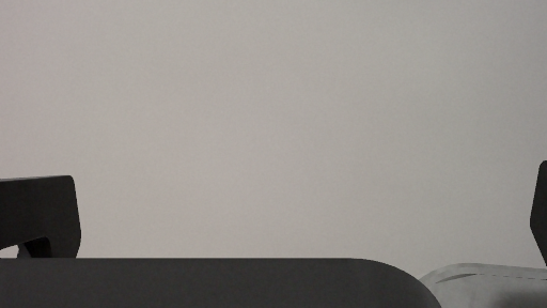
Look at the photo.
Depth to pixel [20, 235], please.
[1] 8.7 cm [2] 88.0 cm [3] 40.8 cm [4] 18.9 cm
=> [1] 8.7 cm
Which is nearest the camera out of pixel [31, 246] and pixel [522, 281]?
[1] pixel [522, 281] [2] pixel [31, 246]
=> [2] pixel [31, 246]
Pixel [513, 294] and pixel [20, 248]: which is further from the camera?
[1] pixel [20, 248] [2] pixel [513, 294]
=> [2] pixel [513, 294]
